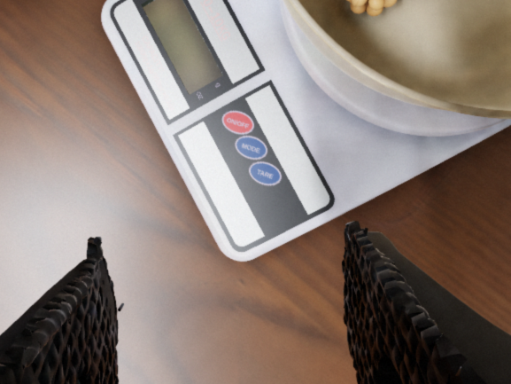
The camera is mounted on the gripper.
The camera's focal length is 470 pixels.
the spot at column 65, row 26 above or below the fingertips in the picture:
above
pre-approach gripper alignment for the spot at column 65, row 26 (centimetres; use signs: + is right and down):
[-8.6, 0.0]
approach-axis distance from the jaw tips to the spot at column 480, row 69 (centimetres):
11.9
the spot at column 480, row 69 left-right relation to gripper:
right
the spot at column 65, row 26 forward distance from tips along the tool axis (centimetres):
18.6
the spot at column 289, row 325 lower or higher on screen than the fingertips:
lower
